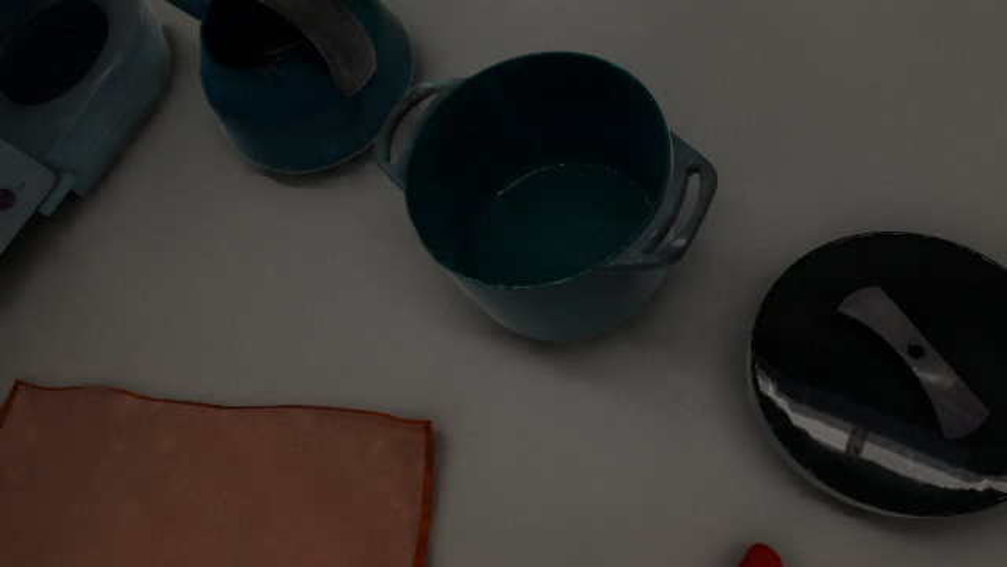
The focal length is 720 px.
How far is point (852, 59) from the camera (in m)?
0.365
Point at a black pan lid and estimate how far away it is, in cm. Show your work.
Location: (903, 347)
Edge pixels: (880, 236), (880, 505)
Size in pixels = 505 - 236 = 269 px
Real size ≈ 10.8 cm
Depth = focal length × real size / size in pixels = 720 × 10.8 / 269 = 28.9 cm
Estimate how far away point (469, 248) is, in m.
0.374
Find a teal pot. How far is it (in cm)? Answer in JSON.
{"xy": [527, 186], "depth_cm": 38.3}
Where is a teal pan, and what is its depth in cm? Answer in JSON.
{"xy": [763, 418], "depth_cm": 28.5}
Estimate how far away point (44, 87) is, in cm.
44.9
